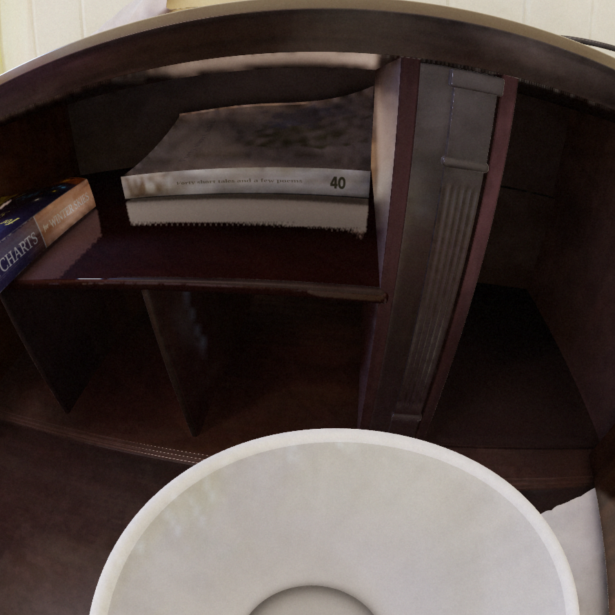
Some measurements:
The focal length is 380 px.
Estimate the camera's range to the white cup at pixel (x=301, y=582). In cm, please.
12.6
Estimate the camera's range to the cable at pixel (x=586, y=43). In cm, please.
15.3
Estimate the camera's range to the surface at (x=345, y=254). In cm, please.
19.6
